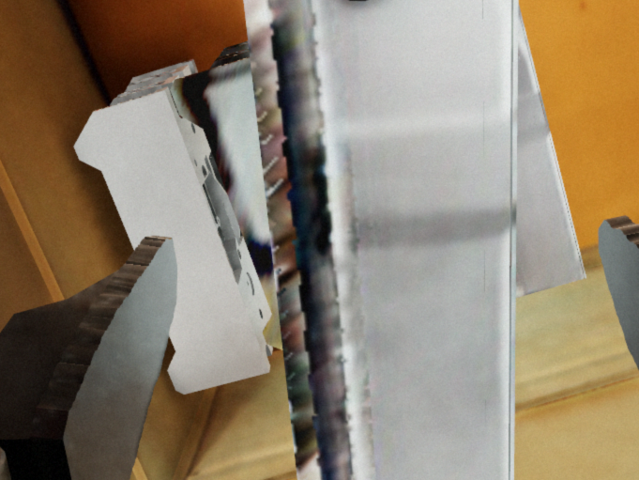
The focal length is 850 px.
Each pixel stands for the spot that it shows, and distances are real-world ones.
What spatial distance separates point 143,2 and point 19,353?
1.079ft

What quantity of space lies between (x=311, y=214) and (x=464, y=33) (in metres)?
0.03

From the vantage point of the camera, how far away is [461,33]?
115 millimetres

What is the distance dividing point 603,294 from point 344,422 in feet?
0.93

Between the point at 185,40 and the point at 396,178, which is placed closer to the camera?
the point at 396,178

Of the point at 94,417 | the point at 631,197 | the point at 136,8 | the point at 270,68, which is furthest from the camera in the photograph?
the point at 631,197

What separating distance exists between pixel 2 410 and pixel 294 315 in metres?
0.06

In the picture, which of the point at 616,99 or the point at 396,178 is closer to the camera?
the point at 396,178

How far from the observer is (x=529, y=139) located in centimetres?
34.3

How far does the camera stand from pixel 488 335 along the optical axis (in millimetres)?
134

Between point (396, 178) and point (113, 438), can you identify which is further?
point (396, 178)

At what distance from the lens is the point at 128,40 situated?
1.324 feet

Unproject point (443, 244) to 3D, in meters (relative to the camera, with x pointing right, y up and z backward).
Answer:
(0.019, -0.001, -0.128)

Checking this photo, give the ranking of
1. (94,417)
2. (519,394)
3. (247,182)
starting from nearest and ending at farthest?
(94,417) → (519,394) → (247,182)

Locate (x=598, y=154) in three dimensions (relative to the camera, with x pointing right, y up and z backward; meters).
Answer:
(0.138, 0.042, -0.420)

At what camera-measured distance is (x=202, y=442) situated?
0.39 m

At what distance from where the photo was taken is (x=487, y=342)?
0.441ft

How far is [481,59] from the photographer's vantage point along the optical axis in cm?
11.7

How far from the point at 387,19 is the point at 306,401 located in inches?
2.46

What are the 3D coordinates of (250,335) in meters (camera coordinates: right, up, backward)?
(-0.031, -0.042, -0.379)

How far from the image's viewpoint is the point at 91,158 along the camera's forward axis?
350mm

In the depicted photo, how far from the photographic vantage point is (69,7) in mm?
398

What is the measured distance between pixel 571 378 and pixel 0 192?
8.60 inches
